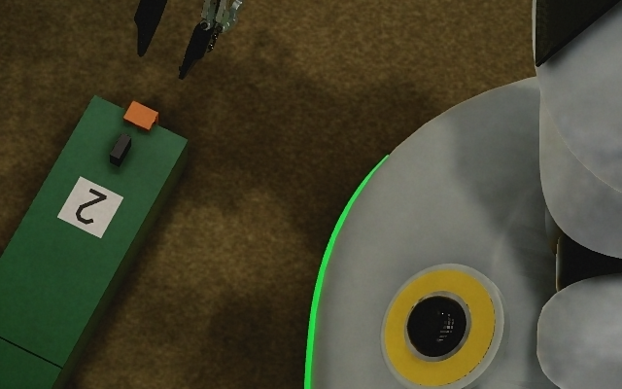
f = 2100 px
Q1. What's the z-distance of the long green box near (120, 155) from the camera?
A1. 1.71 m

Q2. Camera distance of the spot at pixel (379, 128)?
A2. 1.82 m

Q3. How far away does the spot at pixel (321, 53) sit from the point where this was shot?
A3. 1.84 m

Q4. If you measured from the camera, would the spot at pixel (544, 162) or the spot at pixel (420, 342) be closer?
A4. the spot at pixel (544, 162)

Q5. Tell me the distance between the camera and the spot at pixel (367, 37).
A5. 1.85 m

